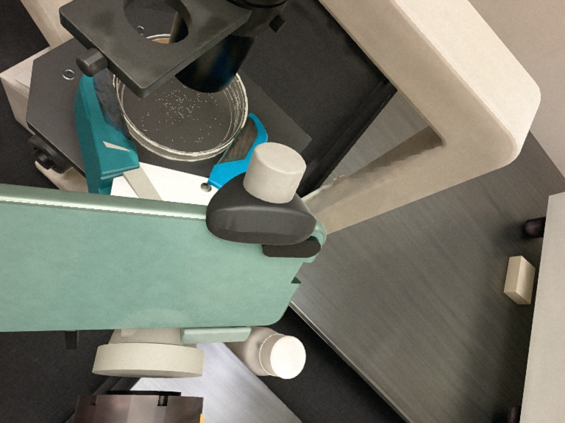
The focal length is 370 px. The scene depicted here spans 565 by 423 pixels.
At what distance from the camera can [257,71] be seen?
594 mm

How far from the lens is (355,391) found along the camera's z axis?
541 millimetres

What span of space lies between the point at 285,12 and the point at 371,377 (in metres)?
0.602

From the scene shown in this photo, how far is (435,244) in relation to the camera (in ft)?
1.476

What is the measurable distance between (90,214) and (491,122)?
0.150 metres

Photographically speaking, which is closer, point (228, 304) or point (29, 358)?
point (228, 304)

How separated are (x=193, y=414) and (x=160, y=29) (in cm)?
30.7

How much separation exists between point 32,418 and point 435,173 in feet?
1.434

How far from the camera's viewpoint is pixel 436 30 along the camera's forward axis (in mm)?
136

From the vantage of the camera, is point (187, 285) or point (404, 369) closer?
point (187, 285)

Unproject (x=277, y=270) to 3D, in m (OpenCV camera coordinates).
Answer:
(-0.002, 0.026, 0.160)

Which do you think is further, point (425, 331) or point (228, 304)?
point (425, 331)

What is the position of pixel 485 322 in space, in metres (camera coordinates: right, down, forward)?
(0.256, 0.139, 0.460)

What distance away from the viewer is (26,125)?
0.408m

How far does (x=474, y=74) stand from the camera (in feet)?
0.458

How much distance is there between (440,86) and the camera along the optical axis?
0.473ft

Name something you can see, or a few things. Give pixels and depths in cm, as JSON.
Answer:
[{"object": "beige microscope", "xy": [490, 92], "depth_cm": 14.1}]

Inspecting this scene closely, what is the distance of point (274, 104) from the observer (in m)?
0.358
